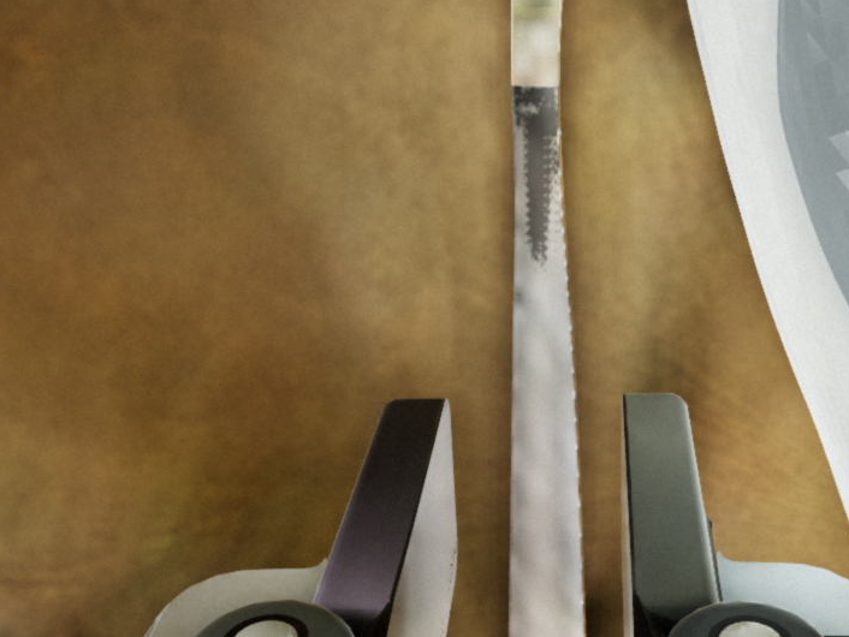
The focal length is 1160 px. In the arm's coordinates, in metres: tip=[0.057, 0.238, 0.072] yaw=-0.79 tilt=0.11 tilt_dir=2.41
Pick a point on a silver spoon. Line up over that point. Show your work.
Silver spoon: pixel (547, 305)
Where the gripper would land: (586, 312)
Gap right in the picture ≈ -0.004 m
Gap up in the picture ≈ 0.006 m
Picture right, in the arm's axes = (cos(yaw), sin(yaw)) = (cos(-0.79), sin(-0.79)) = (0.704, -0.710)
Picture up, in the arm's axes = (-sin(yaw), cos(yaw)) = (0.710, 0.704)
Move = gap right · picture right + gap up · picture up = -0.004 · (0.704, -0.710) + 0.006 · (0.710, 0.704) = (0.001, 0.007) m
New position = tip + move = (0.057, 0.238) + (0.001, 0.007) = (0.058, 0.245) m
Length of the move = √(0.001² + 0.007²) = 0.007 m
Lined up before moving (within 0.02 m)? 0.007 < 0.02, so yes
